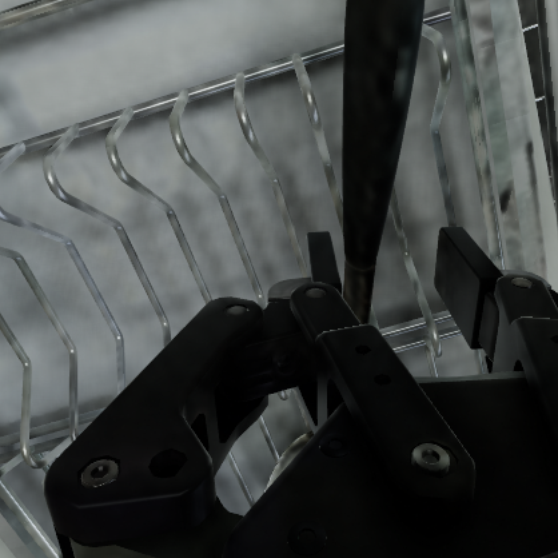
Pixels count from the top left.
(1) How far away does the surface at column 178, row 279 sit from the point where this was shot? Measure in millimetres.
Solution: 283 millimeters
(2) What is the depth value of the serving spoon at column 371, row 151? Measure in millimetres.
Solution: 173 millimeters
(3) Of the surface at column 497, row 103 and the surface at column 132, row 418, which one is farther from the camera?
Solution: the surface at column 497, row 103
